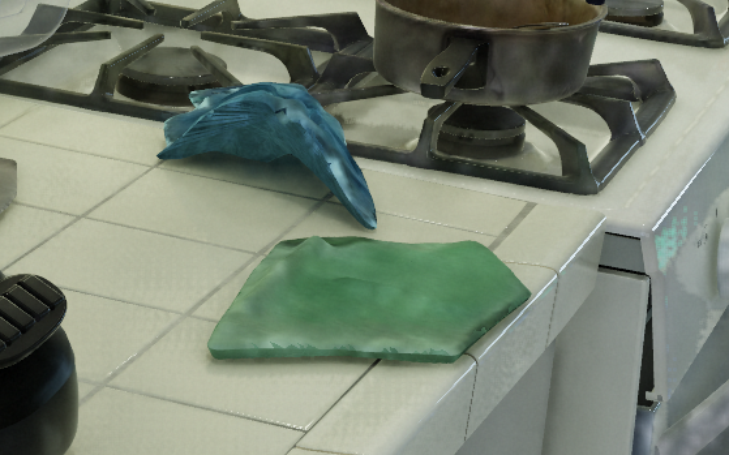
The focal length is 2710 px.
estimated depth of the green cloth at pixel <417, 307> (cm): 146
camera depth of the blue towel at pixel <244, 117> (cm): 166
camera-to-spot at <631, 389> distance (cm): 170
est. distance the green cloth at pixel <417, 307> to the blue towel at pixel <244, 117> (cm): 25
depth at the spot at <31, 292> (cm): 122
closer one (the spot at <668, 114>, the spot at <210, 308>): spot at <210, 308>
